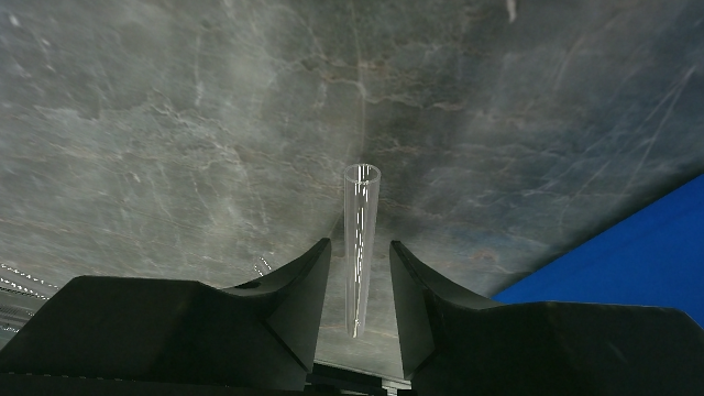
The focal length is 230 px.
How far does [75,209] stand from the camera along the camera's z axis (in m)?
0.153

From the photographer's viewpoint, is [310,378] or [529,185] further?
[310,378]

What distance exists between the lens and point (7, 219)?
16.3cm

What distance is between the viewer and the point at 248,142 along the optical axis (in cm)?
11.5

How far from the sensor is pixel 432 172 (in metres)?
0.120

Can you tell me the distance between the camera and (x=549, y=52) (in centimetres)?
8.6

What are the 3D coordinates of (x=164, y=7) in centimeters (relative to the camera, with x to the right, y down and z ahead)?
(-7.0, -7.1, 8.4)

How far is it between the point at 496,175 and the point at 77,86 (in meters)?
0.206

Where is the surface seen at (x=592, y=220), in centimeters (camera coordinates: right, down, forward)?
(14.2, 1.3, 13.4)

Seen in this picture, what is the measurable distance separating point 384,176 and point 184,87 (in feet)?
0.336

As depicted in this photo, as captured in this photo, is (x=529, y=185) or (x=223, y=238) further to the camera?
(x=223, y=238)

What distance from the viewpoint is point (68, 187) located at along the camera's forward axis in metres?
0.141

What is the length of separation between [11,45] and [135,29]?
58mm

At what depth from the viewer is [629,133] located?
0.335 feet

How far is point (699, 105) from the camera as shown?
9.4cm

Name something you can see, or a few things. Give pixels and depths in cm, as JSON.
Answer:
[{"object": "large clear test tube", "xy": [363, 217], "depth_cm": 11.8}]

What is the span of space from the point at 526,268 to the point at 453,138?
12.5 centimetres

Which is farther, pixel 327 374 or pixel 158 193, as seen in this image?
pixel 327 374
